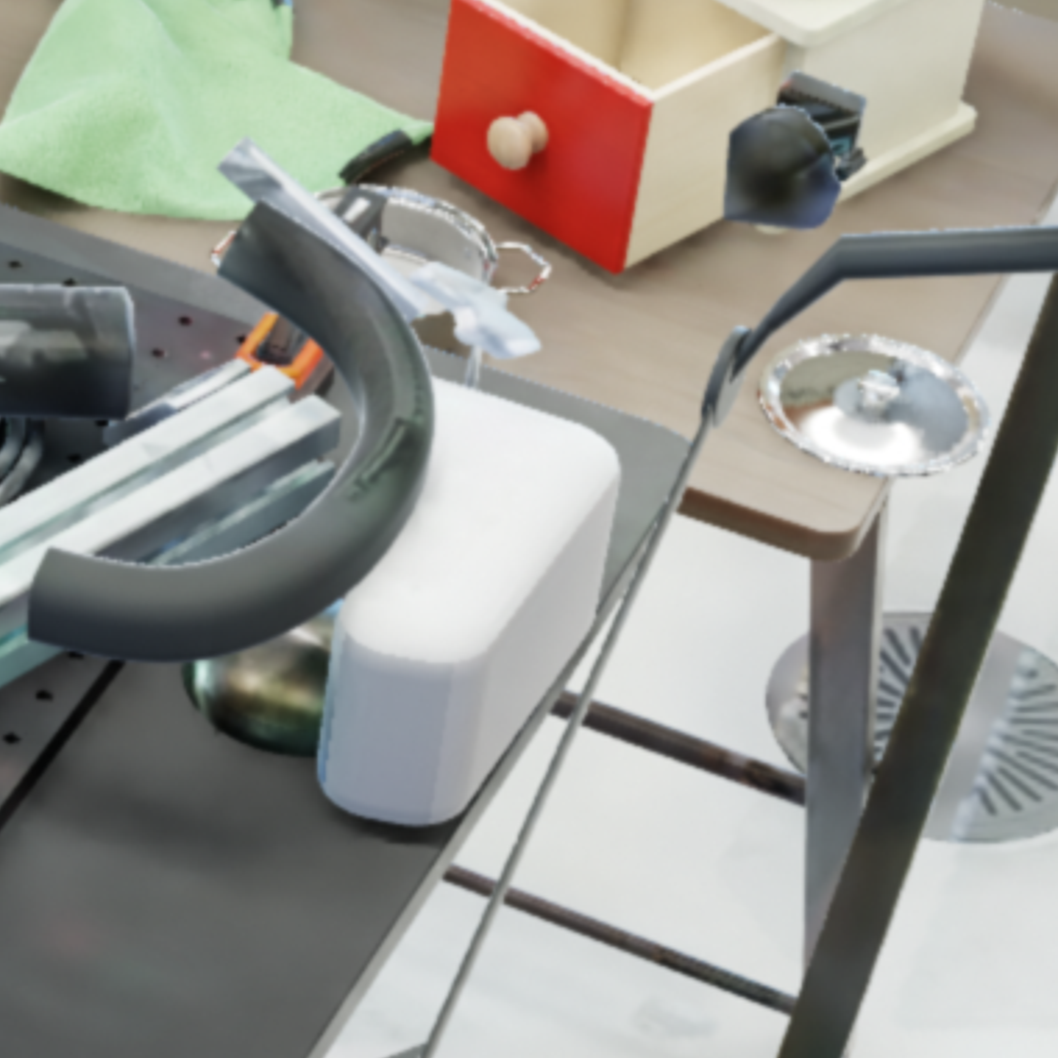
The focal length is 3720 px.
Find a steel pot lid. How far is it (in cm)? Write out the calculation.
Position in the image: (878, 399)
Opposite edges: (760, 377), (988, 434)
Span in the image = sqrt((988 - 760)^2 + (434 - 377)^2) = 235 px
Real span: about 9.8 cm
Distance from the camera = focal length * real span / span in the image = 3720 * 9.8 / 235 = 155.1 cm
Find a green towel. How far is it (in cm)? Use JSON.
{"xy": [101, 121], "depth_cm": 166.6}
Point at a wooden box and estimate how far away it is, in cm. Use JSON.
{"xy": [591, 96], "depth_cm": 160.1}
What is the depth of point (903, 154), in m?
1.723
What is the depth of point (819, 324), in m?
1.630
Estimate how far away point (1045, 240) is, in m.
1.167
